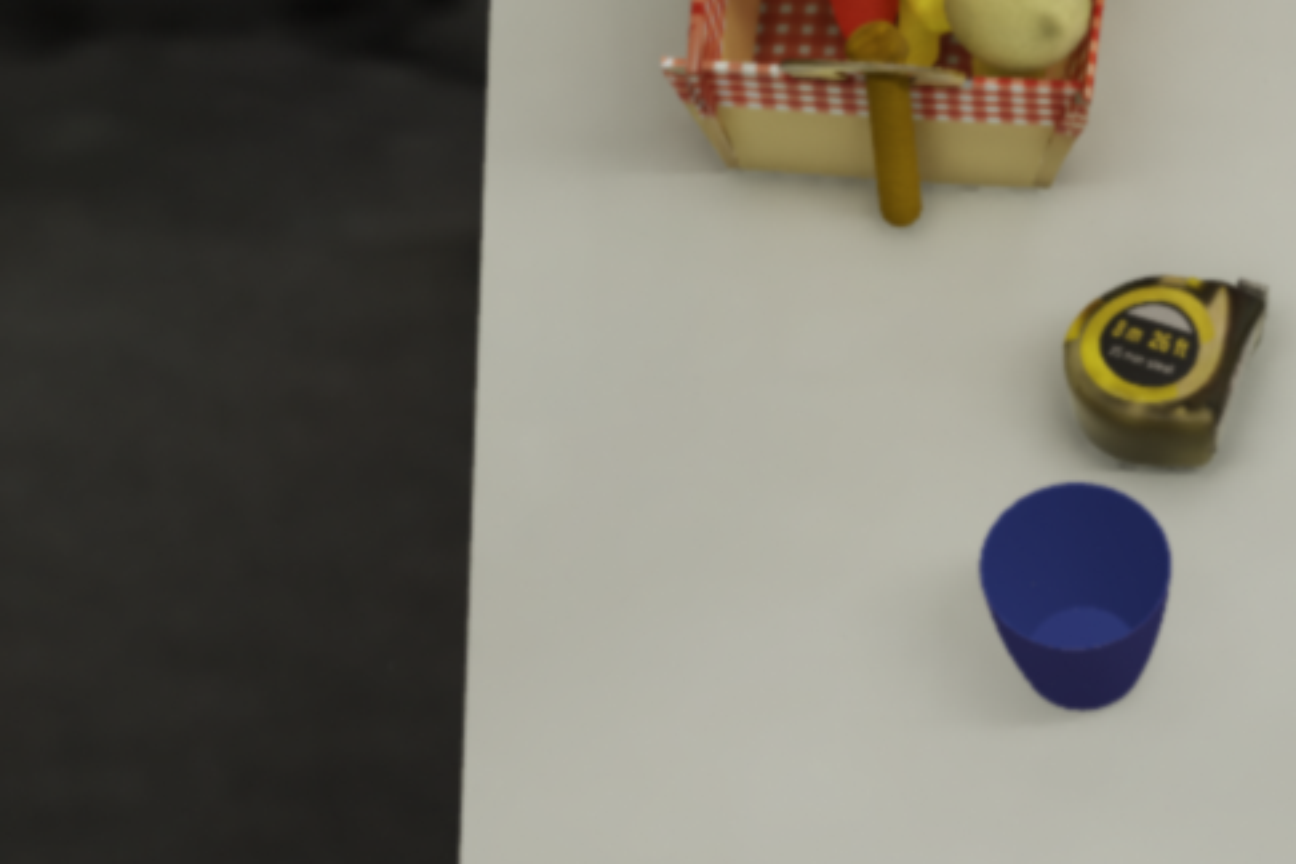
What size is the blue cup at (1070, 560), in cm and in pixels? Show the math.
Real span ≈ 9.1 cm
Endpoints: (1035, 490), (1133, 686)
Apparent span = √((1133 - 1035)² + (686 - 490)²) = 219 px
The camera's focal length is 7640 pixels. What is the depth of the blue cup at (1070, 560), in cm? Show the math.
Depth = focal length × real span / apparent span = 7640 × 9.1 / 219 = 317.5 cm
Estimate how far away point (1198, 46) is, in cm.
330.1
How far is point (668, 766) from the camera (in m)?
3.132
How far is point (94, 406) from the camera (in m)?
4.126
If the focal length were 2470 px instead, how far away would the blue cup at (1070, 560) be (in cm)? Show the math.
Depth = focal length × real span / apparent span = 2470 × 9.1 / 219 = 102.6 cm
